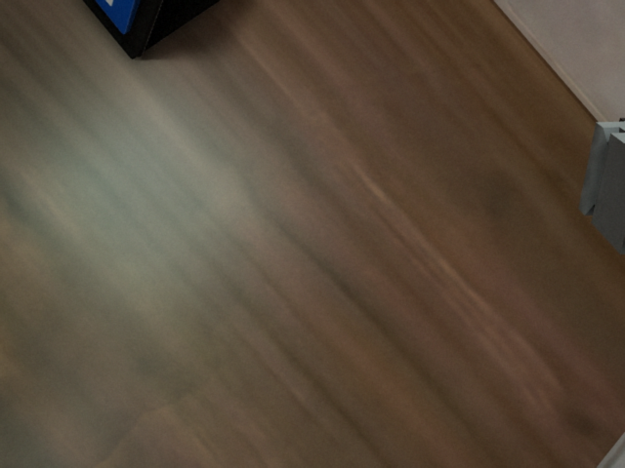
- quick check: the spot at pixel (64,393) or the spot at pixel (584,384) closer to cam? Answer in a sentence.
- Pretty sure it's the spot at pixel (64,393).
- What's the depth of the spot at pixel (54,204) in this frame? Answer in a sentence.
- I'd say 33.4 cm.
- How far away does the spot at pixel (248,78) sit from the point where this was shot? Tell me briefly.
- Maybe 36.8 cm.
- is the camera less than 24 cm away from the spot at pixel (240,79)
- no
